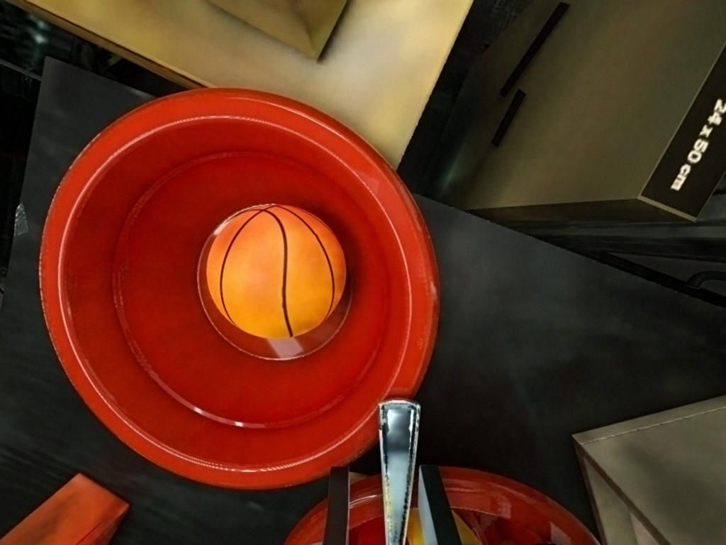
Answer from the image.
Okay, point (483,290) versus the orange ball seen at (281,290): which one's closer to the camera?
orange ball seen at (281,290)
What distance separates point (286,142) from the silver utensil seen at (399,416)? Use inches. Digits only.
4.7
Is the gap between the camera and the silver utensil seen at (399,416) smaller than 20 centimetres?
yes
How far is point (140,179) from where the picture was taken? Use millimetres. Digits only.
130
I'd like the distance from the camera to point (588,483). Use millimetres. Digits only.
174
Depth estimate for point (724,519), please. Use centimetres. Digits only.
11.6
